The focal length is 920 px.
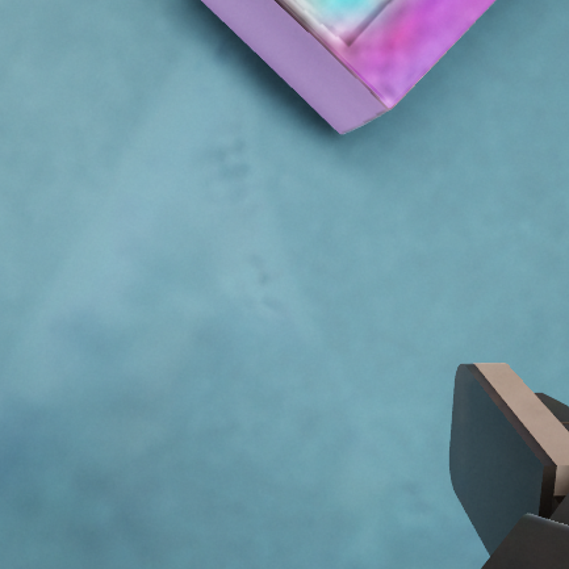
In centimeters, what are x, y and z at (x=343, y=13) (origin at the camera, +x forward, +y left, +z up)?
(19.0, -1.2, 5.5)

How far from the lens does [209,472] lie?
230 millimetres

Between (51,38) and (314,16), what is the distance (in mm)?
67

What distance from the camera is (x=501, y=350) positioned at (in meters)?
0.245

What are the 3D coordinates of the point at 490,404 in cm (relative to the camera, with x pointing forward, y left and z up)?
(13.2, -2.9, -1.7)

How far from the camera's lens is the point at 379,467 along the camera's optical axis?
0.240 meters

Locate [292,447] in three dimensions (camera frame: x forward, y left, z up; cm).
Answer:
(23.4, -0.2, -4.1)

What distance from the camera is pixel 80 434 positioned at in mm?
223

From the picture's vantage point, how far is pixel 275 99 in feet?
0.751

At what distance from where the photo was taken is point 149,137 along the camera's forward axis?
0.223m

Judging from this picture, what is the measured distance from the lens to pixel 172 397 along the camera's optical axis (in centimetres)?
22.7

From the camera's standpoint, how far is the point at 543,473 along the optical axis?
113 mm

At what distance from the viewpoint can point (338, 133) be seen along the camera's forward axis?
233 mm
